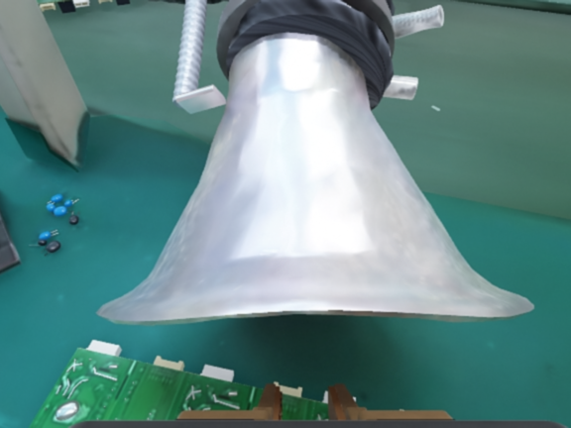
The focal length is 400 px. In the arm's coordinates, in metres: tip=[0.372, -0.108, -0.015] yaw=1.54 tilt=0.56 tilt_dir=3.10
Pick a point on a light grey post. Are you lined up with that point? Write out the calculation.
Light grey post: at (9, 39)
Where the gripper would land: (301, 417)
Gap right in the picture: about -0.180 m
Gap up in the picture: about 0.195 m
Picture right, in the arm's axes = (cos(yaw), sin(yaw)) = (cos(1.54), sin(1.54)) = (0.031, 1.000)
Picture up, in the arm's axes = (-sin(yaw), cos(yaw)) = (-1.000, 0.031)
Move = gap right * picture right + gap up * picture up = -0.180 * (0.031, 1.000) + 0.195 * (-1.000, 0.031) = (-0.201, -0.174) m
New position = tip + move = (0.372, -0.108) + (-0.201, -0.174) = (0.171, -0.282) m
Distance to move = sqrt((-0.201)^2 + (-0.174)^2) = 0.266 m
Lined up (within 0.02 m)? 0.266 >= 0.02, so no
